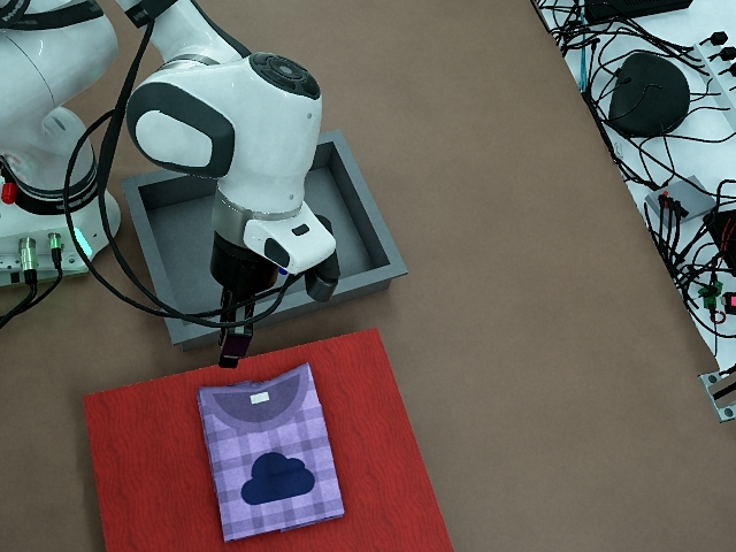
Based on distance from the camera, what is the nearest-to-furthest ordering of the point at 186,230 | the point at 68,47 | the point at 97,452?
the point at 68,47, the point at 97,452, the point at 186,230

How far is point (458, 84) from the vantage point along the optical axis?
57.74 inches

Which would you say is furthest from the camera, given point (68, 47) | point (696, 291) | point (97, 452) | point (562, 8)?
point (562, 8)

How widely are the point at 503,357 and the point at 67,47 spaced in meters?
0.786

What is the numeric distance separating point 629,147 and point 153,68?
950mm

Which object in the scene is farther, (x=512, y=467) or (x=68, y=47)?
(x=512, y=467)

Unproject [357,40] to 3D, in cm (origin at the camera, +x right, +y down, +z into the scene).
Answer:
(-2.2, -48.0, 147.7)

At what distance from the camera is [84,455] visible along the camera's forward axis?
3.354 ft

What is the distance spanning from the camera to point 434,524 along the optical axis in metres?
0.983

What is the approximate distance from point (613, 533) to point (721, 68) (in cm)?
104.7

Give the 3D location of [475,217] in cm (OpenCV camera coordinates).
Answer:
(19.6, -10.6, 132.1)

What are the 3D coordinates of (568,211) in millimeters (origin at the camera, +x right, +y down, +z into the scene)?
(378, -122, 1363)

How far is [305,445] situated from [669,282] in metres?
0.757

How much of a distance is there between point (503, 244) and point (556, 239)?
0.104m

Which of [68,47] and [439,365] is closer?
[68,47]

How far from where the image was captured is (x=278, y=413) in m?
0.992

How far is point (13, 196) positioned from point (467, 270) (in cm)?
72.6

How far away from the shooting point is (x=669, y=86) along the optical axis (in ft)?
4.994

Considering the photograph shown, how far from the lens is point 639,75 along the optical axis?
1.524 meters

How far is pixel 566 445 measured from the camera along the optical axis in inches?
45.11

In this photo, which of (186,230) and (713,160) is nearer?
(186,230)

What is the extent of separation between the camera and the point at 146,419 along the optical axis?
0.985 meters

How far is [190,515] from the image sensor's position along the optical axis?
93.8 cm
